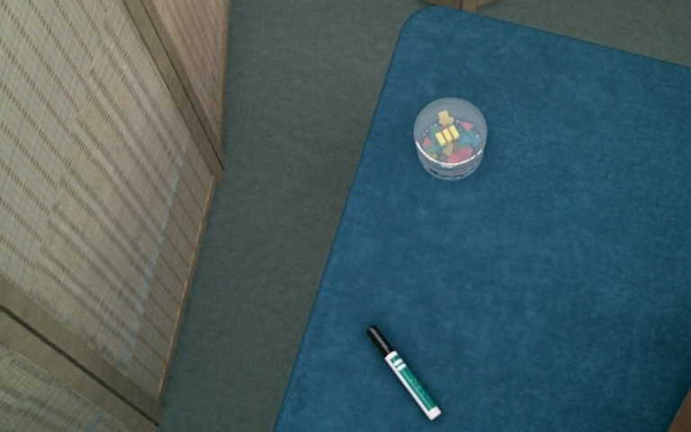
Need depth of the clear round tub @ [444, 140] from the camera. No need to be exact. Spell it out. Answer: one hundred ninety-five centimetres
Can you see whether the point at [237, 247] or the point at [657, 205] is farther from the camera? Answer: the point at [237, 247]
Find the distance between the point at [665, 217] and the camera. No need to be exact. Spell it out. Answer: one hundred ninety-seven centimetres
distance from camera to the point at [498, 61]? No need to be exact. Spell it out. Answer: two hundred five centimetres
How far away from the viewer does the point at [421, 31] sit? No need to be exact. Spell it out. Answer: two hundred seven centimetres
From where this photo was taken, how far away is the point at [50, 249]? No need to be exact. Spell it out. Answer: one hundred ninety-five centimetres
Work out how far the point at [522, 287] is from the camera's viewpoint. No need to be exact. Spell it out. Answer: one hundred ninety-six centimetres
